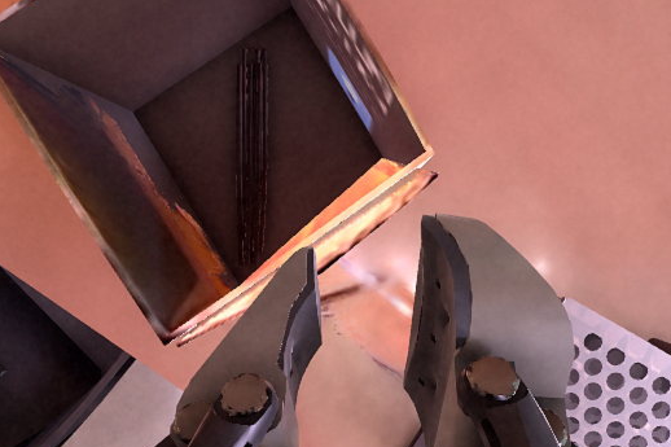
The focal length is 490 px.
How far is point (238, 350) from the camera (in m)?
0.10
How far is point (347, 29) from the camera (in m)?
0.20
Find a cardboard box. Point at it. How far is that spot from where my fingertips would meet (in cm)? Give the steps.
Where the fingertips would meet: at (362, 257), depth ≈ 12.9 cm
Cardboard box: at (126, 105), depth ≈ 28.3 cm
Forward = object depth - fingertip depth = 28.3 - 12.9 = 15.4 cm
Right of the fingertips ≈ -13.2 cm
Down from the fingertips ≈ -8.8 cm
Straight-line distance = √(forward² + right² + down²) = √(15.4² + (-13.2)² + (-8.8)²) = 22.1 cm
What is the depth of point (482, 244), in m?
0.09
